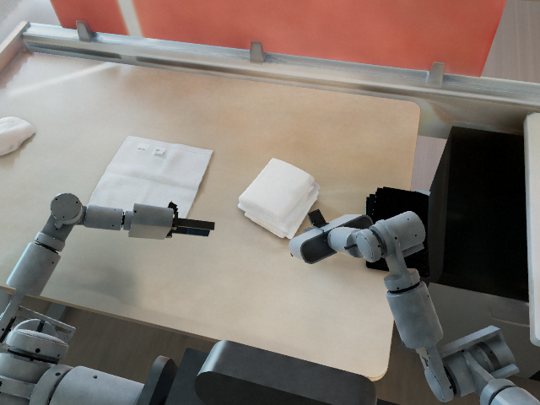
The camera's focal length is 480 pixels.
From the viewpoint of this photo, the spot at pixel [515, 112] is 1.57 metres away.
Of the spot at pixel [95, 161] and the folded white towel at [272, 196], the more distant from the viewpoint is the spot at pixel [95, 161].
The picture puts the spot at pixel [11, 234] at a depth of 1.38 metres.
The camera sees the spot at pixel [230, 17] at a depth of 1.60 metres.
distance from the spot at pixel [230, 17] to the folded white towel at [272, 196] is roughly 0.68 metres
